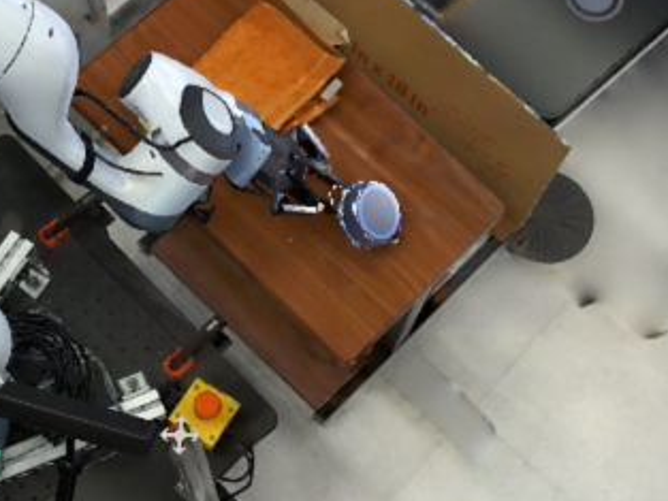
Q1. Give me the depth of the spot at pixel (86, 318).
A1. 1.79 metres

Q2. What's the camera depth reading for the spot at pixel (336, 267)?
A2. 1.81 metres

Q3. Please report the distance between the lens and the spot at pixel (553, 216).
A3. 2.67 metres

Q4. What distance is the spot at pixel (129, 207) from the camera at?
A4. 1.53 metres

Q5. What depth does the camera see the spot at pixel (103, 116) at?
A5. 1.86 metres

